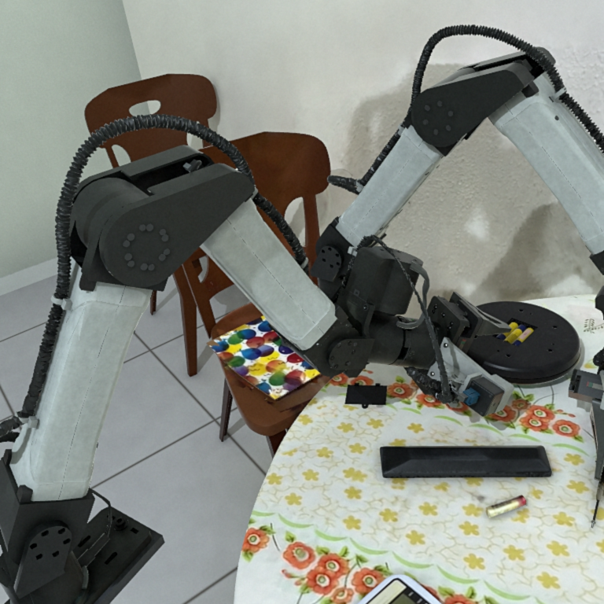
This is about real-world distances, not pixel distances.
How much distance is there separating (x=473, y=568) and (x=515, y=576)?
0.121 feet

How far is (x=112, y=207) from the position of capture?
45.3 cm

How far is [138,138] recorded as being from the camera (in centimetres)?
200.9

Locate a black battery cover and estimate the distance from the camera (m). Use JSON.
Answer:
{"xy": [376, 391], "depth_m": 0.804}

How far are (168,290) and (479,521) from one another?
6.401 ft

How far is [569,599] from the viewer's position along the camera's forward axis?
55.4 cm

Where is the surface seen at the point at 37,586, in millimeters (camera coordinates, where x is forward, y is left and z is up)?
(531, 222, -238)

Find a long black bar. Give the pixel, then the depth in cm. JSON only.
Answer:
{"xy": [501, 458], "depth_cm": 67.0}

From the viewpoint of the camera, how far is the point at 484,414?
0.66 m

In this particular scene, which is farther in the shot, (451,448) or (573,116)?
(451,448)

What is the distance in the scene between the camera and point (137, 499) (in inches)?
62.65

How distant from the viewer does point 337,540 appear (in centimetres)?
63.0

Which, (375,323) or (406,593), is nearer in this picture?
(406,593)

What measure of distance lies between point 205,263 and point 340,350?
200.9cm

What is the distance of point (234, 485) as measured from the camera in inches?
62.74

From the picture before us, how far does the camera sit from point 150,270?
0.47 m

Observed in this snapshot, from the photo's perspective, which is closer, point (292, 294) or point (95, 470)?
point (292, 294)

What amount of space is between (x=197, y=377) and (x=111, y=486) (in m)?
0.45

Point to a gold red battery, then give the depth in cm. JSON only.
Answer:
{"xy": [502, 506], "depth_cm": 63.0}

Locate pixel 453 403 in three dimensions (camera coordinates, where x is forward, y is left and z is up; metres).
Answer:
(0.668, -0.160, -0.107)
